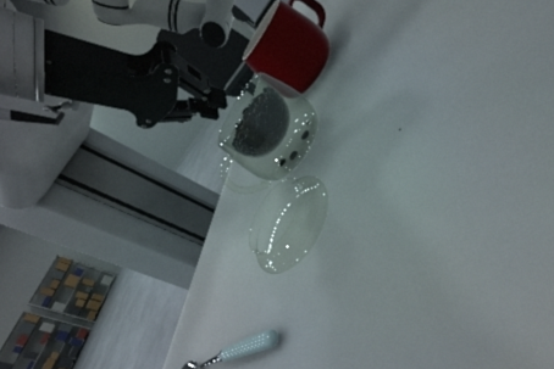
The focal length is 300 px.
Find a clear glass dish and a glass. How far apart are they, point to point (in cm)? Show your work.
Clear glass dish: at (299, 224), depth ≈ 22.3 cm
Glass: at (273, 138), depth ≈ 27.8 cm
Offset in the image plane ≈ 8.2 cm
Depth offset = 27.8 − 22.3 = 5.5 cm
Total distance = √(offset in the image plane² + depth offset²) = √(8.2² + 5.5²) = 9.9 cm
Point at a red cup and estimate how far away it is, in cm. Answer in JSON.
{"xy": [284, 39], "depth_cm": 34.3}
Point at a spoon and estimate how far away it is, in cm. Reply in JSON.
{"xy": [262, 344], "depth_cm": 21.1}
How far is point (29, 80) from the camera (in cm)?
20.5
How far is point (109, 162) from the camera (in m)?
0.621
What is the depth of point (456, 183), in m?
0.151
